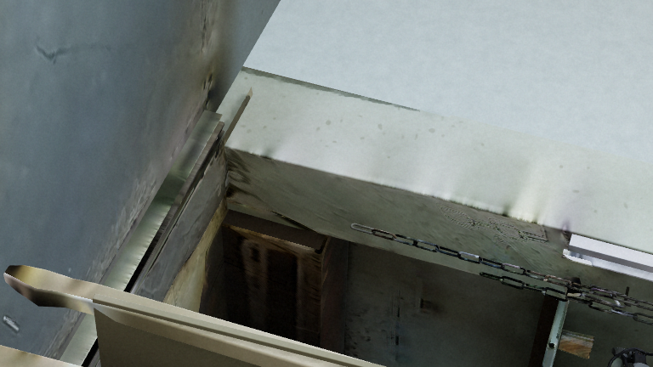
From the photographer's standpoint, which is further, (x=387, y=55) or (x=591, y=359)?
(x=591, y=359)

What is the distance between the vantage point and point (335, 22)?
283.1 centimetres

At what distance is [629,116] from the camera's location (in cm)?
264.5

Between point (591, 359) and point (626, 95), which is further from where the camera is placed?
point (591, 359)

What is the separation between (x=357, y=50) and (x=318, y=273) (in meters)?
0.49

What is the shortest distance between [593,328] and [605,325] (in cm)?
3.3

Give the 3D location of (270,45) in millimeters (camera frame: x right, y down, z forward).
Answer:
(-121, -301, 2777)

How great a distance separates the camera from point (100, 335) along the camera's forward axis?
1.41 meters

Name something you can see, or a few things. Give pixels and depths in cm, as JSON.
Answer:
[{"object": "dark metal chain", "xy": [575, 299], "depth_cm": 247.4}]

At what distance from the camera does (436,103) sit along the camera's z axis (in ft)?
8.74

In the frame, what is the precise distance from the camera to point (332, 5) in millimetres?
2870

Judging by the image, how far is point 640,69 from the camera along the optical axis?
2743 millimetres

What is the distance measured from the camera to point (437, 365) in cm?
317.3

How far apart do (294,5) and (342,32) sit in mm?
140

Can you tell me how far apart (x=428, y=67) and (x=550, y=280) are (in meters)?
0.56

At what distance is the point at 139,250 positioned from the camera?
232.3 centimetres

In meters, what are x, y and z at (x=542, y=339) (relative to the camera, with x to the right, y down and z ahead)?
(0.493, 0.357, 2.918)
